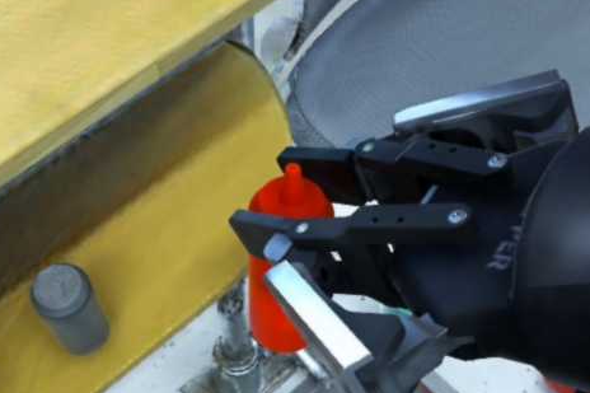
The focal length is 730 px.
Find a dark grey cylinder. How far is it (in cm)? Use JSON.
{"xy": [85, 322], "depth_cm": 34.0}
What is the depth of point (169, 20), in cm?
23.4
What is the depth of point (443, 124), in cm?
26.0
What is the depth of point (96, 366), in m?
0.37
